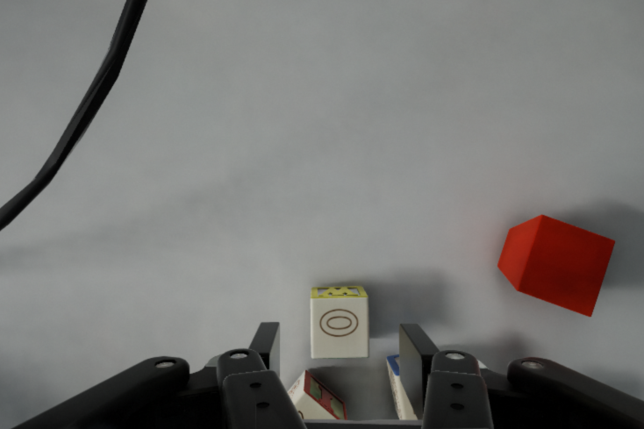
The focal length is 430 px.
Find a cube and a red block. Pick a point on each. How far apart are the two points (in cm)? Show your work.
Cube: pixel (332, 308), depth: about 21.5 cm
Red block: pixel (553, 266), depth: about 21.5 cm
Gap across the image: about 11.4 cm
Depth gap = 21.5 - 21.5 = 0.0 cm
Total distance = sqrt(gap across the image^2 + depth gap^2) = sqrt(11.4^2 + 0.0^2) = 11.4 cm
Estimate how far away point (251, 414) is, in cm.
7.5
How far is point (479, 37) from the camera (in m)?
0.25
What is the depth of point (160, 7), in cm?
25.3
